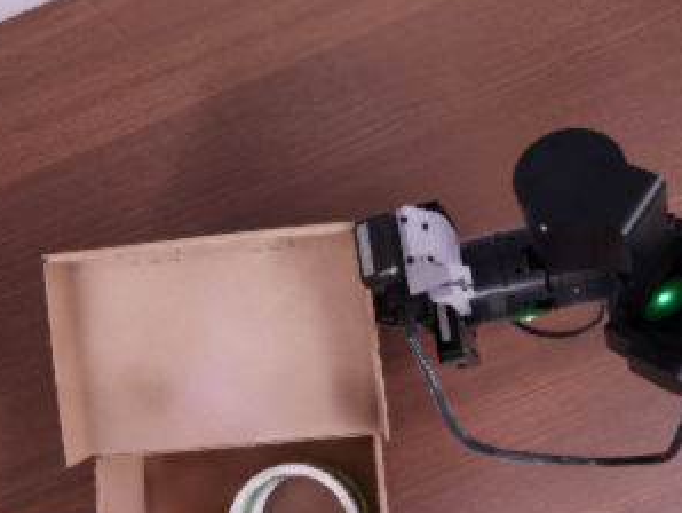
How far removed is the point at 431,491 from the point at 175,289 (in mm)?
261

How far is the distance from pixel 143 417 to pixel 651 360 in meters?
0.313

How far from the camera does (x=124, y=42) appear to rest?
0.718 meters

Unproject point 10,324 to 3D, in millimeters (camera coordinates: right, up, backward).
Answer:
(-277, -57, -659)

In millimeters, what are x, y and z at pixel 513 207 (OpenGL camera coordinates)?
(141, 40, -676)

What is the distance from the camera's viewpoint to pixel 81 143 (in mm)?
696

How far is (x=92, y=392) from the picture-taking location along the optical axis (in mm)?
525

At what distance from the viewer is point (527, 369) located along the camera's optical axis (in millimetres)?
644

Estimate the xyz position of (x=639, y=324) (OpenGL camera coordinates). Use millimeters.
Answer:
(165, -38, -458)

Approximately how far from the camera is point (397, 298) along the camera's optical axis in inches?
17.74

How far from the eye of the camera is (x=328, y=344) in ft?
1.702

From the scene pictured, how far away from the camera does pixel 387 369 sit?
2.119 ft

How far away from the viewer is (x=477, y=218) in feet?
2.212

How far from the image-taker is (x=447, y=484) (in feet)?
2.048
